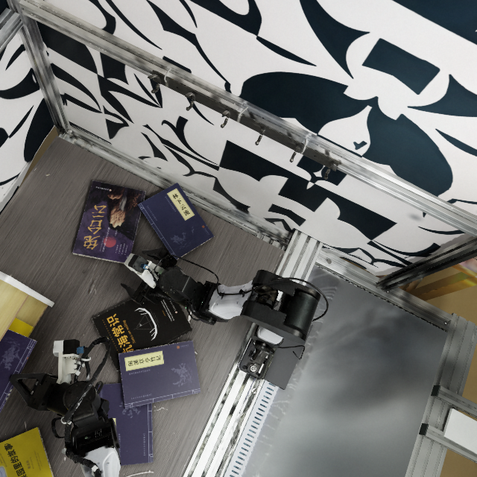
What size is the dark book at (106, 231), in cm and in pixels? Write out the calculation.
Actual span ~ 20.9 cm
Edges: (100, 259), (118, 185)
Span in the image = sqrt((118 - 100)**2 + (259 - 185)**2) = 76 px
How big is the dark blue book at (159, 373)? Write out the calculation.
Actual span ~ 18.3 cm
Edges: (121, 381), (196, 367)
Span in the image = sqrt((196 - 121)**2 + (381 - 367)**2) = 76 px
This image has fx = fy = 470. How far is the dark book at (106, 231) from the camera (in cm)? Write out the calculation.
Depth = focal length * actual span / span in the image = 470 * 20.9 / 76 = 129.2 cm
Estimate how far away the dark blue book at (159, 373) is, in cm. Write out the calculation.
Depth = focal length * actual span / span in the image = 470 * 18.3 / 76 = 113.2 cm
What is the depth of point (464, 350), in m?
1.317
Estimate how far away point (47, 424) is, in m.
1.091
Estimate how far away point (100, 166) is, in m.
1.299
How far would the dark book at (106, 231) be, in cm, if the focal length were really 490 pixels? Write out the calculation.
Depth = focal length * actual span / span in the image = 490 * 20.9 / 76 = 134.8 cm
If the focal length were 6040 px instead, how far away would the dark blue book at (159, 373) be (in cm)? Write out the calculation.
Depth = focal length * actual span / span in the image = 6040 * 18.3 / 76 = 1454.4 cm
